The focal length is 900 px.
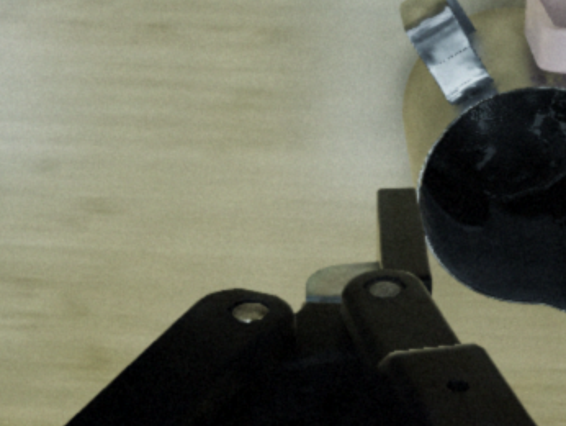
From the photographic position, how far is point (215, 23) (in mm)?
328

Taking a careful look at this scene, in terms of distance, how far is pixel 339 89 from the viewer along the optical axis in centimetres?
33.3

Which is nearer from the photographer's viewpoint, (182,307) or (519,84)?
(519,84)

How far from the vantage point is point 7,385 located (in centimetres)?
40.9

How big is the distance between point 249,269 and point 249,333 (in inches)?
10.04

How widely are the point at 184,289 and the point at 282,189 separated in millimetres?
62

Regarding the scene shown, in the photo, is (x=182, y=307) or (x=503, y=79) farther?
(x=182, y=307)

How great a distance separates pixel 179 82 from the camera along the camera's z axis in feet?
1.11

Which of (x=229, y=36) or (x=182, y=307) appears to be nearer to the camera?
(x=229, y=36)

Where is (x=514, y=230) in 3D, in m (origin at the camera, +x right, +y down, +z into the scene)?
(0.082, 0.006, 0.314)

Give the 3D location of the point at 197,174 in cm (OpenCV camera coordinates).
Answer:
(-3.3, -1.5, 35.5)

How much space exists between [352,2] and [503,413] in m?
0.25

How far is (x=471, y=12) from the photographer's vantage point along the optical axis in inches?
12.38

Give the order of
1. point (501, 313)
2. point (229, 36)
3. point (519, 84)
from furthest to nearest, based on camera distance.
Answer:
point (501, 313)
point (229, 36)
point (519, 84)

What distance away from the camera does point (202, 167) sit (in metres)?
0.35

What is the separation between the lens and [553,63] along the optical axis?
239 millimetres

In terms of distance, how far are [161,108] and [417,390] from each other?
26.4 centimetres

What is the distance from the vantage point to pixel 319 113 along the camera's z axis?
33.8 cm

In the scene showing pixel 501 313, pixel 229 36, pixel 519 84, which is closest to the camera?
pixel 519 84

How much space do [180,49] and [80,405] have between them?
0.556 feet

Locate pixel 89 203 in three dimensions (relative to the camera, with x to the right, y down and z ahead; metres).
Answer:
(-0.077, -0.004, 0.366)

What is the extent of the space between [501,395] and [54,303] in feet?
1.04

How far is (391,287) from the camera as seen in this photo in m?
0.12
